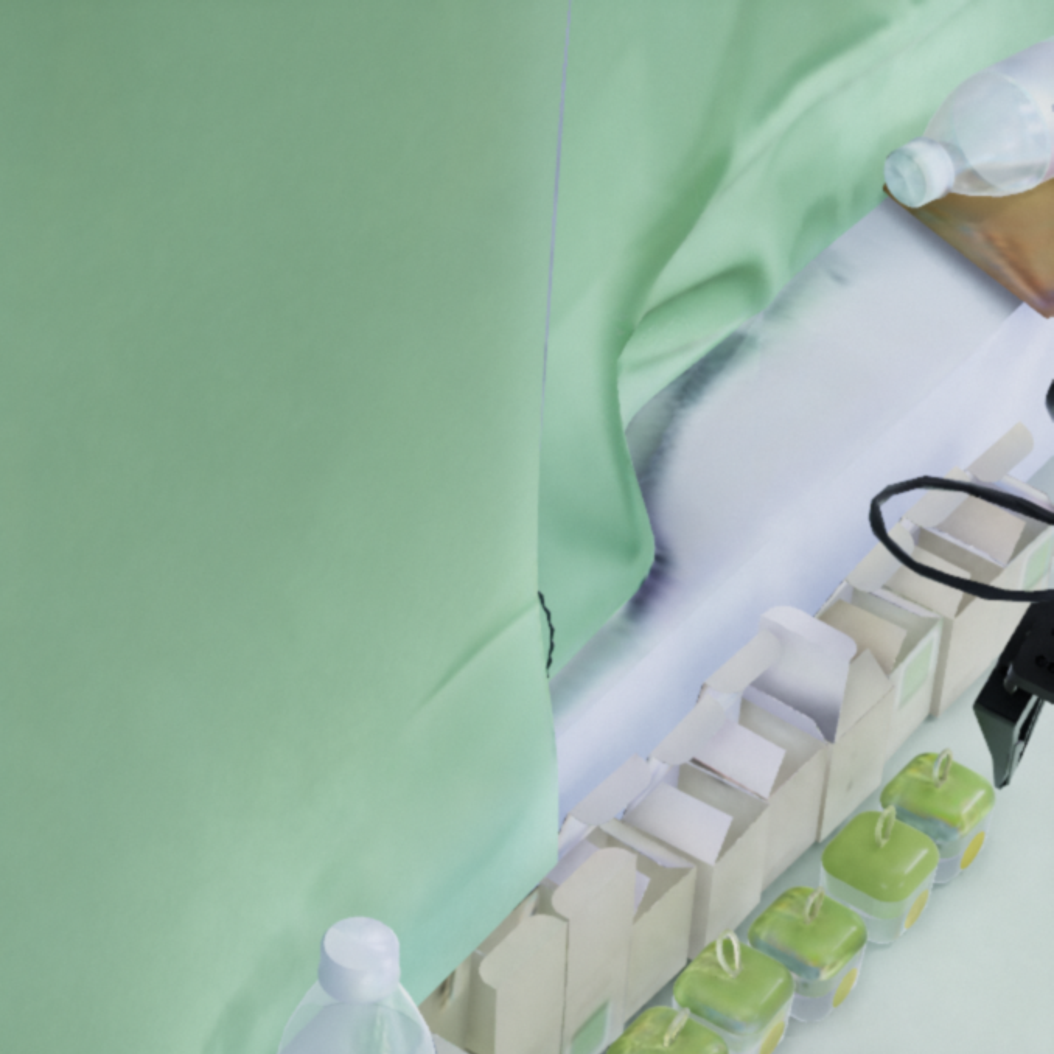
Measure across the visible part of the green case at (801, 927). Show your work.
Actual size ≈ 4.4 cm
Edge pixels: (770, 904), (848, 962)
Apparent size = √((848 - 770)² + (962 - 904)²) = 97 px
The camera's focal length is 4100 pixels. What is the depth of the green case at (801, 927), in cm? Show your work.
Distance from the camera = focal length × actual size / apparent size = 4100 × 4.4 / 97 = 186.0 cm
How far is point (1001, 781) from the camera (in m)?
1.824
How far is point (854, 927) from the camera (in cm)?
184.5
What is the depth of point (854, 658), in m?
1.944
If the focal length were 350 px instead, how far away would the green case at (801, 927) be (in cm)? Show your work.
Distance from the camera = focal length × actual size / apparent size = 350 × 4.4 / 97 = 15.9 cm
